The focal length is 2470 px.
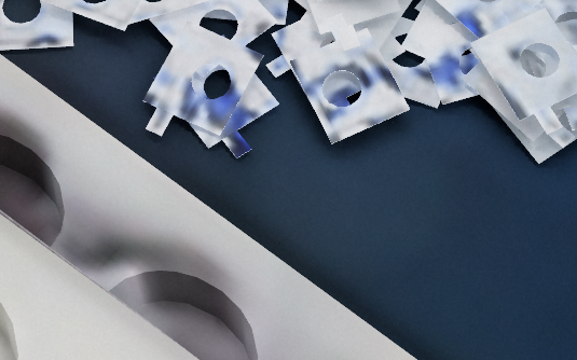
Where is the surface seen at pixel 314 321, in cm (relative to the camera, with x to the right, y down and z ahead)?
(0.4, 2.2, 37.5)

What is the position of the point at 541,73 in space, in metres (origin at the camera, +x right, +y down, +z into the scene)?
(0.041, -0.017, 0.400)

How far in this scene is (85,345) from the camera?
34.2cm

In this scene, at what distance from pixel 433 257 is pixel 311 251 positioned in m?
0.019

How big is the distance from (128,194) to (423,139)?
5.0cm

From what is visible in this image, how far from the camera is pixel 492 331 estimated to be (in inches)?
15.21

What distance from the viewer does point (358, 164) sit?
0.399 metres

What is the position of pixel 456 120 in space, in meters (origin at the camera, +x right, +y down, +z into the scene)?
(0.027, -0.010, 0.403)

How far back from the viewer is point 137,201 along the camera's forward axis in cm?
38.4

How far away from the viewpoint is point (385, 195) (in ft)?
1.302

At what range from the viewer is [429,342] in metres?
0.386

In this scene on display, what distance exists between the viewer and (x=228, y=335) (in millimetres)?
384

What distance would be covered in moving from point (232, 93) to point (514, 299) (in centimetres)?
5.7

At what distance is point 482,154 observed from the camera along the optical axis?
1.312ft

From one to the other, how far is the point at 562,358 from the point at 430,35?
60 millimetres

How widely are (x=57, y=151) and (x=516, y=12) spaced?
0.257 feet

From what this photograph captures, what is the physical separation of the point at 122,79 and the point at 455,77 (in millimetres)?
55

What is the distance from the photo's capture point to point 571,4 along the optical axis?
0.404 metres
